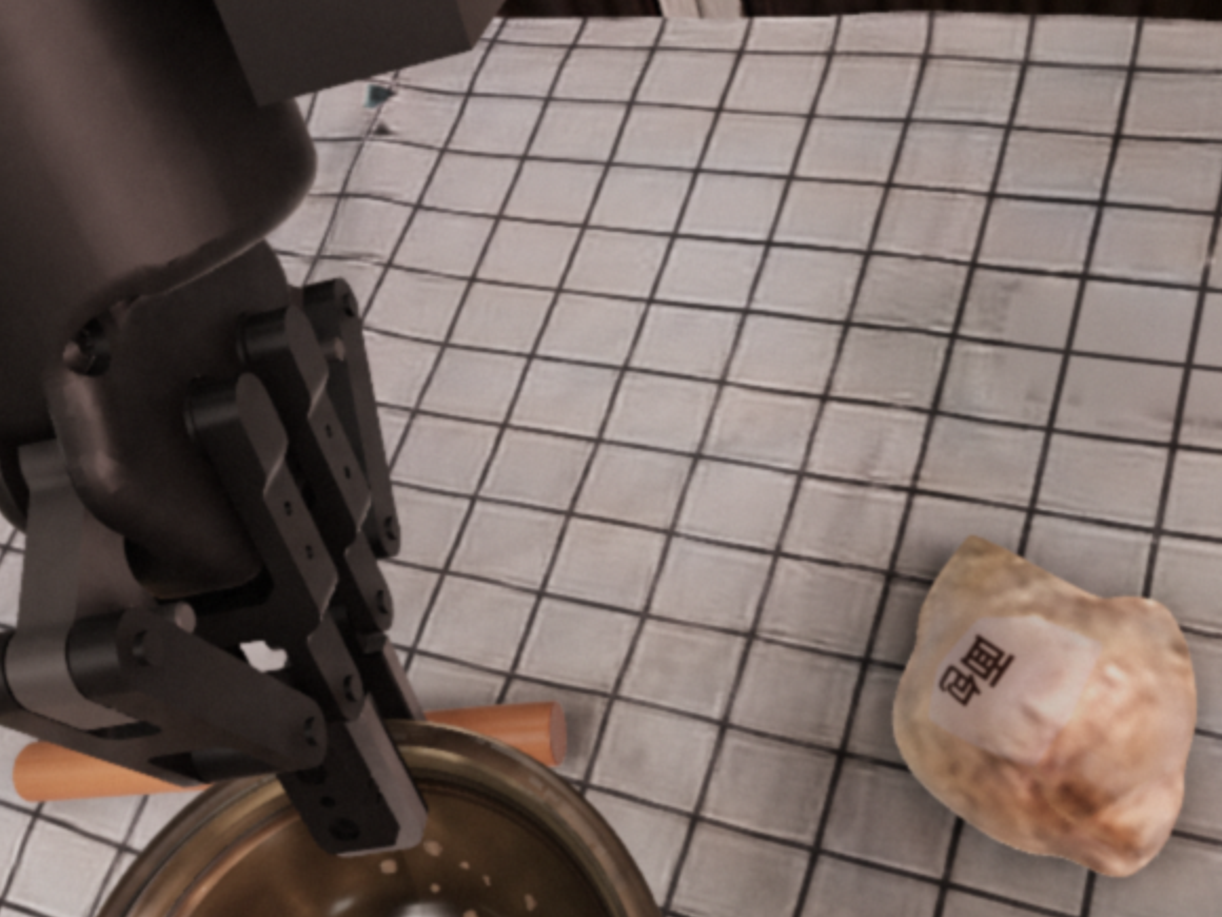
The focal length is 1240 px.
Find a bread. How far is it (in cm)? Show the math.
Pixel: (1098, 770)
Opposite edges: (908, 660), (1185, 761)
Apparent size = sqrt((1185 - 908)^2 + (761 - 660)^2) = 295 px
Actual size ≈ 9.9 cm
Distance from the camera = focal length * actual size / apparent size = 1240 * 9.9 / 295 = 41.6 cm
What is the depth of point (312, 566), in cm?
21.2
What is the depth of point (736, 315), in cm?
56.7
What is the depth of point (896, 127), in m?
0.588
